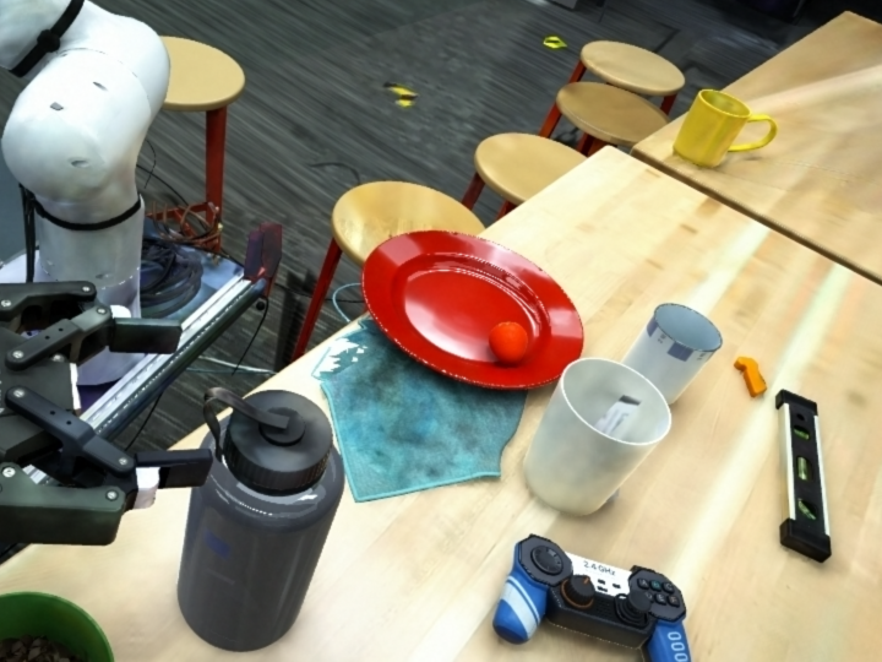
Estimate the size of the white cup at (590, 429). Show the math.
Real size ≈ 14.4 cm
Endpoints: (534, 493), (640, 374)
Apparent size = √((640 − 534)² + (493 − 374)²) = 159 px
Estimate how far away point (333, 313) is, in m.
2.318
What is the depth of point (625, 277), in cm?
102.4
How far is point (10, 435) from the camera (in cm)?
34.4
